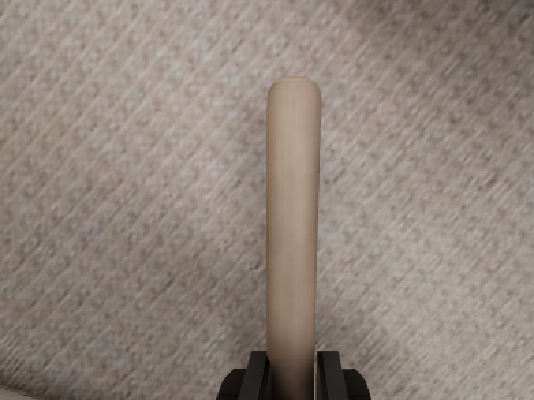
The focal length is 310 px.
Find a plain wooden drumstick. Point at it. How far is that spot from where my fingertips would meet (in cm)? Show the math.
Where the fingertips would meet: pixel (294, 392), depth: about 9.5 cm
Plain wooden drumstick: pixel (291, 228), depth: about 8.4 cm
Forward = object depth - fingertip depth = 8.4 - 9.5 = -1.1 cm
Right of the fingertips: about -0.1 cm
Down from the fingertips: about -5.1 cm
Total distance = sqrt(forward^2 + right^2 + down^2) = sqrt((-1.1)^2 + (-0.1)^2 + (-5.1)^2) = 5.2 cm
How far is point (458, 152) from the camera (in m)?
0.143
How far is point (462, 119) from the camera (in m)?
0.141
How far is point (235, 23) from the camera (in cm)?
13.3
